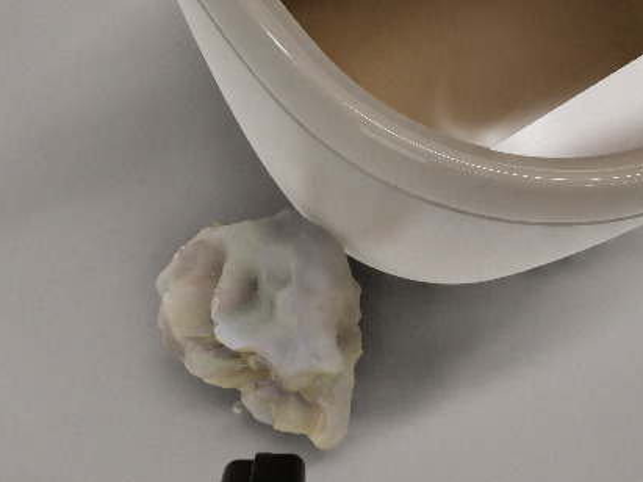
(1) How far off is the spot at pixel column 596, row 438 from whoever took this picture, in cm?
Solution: 25.1cm
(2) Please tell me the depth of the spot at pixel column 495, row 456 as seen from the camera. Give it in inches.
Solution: 9.9in
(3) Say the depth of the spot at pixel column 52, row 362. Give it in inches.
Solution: 10.0in
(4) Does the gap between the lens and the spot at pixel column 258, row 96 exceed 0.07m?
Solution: yes
